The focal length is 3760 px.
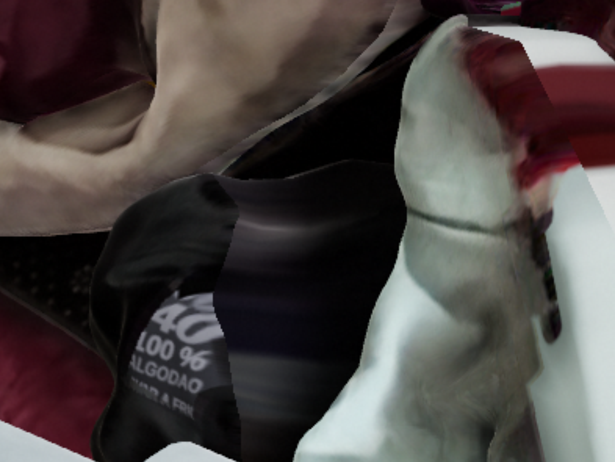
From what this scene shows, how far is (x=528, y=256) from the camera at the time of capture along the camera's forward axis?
103.0cm

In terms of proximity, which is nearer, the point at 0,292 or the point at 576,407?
the point at 576,407

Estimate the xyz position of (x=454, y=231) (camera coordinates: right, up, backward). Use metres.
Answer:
(0.041, 0.000, -1.043)

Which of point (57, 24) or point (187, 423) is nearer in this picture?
point (187, 423)

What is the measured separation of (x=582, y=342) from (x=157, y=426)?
0.122m

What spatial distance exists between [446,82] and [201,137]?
10.0 centimetres

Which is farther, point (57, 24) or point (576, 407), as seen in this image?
point (57, 24)

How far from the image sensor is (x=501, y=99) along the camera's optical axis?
104.6 centimetres

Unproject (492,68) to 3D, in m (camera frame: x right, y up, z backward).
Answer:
(0.052, 0.045, -1.051)

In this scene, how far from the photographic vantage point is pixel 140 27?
1139 millimetres

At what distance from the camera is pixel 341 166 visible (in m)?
1.120

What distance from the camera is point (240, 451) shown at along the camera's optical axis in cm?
105.1

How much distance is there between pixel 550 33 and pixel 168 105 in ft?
0.386

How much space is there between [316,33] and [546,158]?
0.383ft

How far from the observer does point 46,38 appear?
114.2 centimetres

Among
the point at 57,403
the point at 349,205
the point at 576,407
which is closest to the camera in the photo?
the point at 576,407

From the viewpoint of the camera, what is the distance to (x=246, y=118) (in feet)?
3.701

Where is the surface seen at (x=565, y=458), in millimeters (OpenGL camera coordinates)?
(69, -61, -1011)

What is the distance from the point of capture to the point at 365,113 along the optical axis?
3.773 ft

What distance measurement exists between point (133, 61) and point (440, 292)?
163mm

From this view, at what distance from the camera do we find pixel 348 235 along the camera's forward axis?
1.100 m

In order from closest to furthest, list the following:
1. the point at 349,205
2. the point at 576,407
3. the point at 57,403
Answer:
the point at 576,407 < the point at 349,205 < the point at 57,403

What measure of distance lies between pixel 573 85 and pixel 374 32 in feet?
0.302
